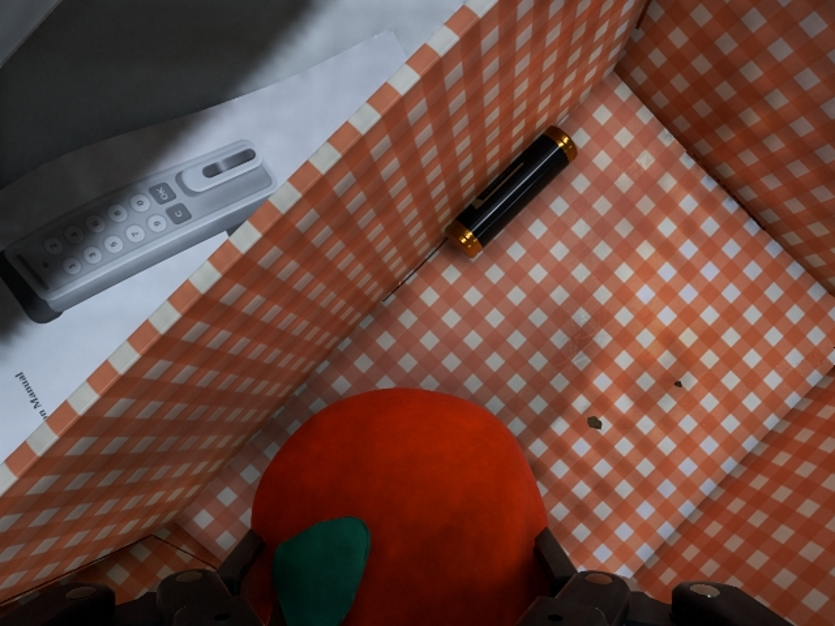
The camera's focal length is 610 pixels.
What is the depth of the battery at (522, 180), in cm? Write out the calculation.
True size: about 5.1 cm
Endpoints: (455, 246), (568, 136)
Apparent size = sqrt((568 - 455)^2 + (246 - 136)^2) = 158 px
Depth = focal length * true size / apparent size = 610 * 5.1 / 158 = 19.7 cm
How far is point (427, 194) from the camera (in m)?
0.162
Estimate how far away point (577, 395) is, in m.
0.207
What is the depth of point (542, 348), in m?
0.207
